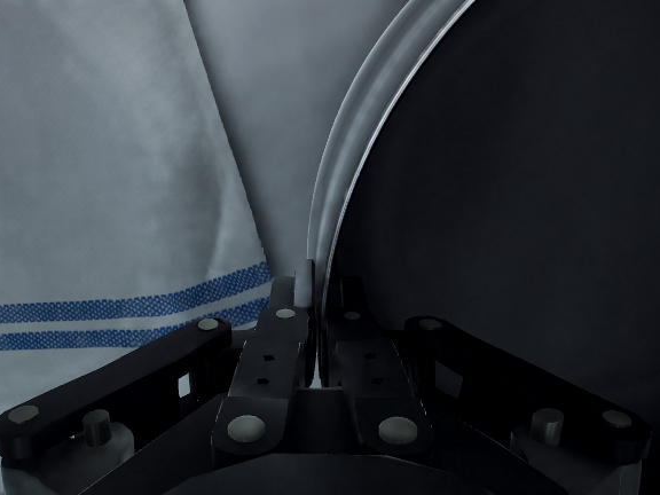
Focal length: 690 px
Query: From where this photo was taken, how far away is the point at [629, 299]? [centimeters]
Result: It's 29.2cm away.
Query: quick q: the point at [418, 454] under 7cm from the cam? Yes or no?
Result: no
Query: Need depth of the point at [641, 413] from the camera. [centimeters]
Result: Close to 31.0cm.
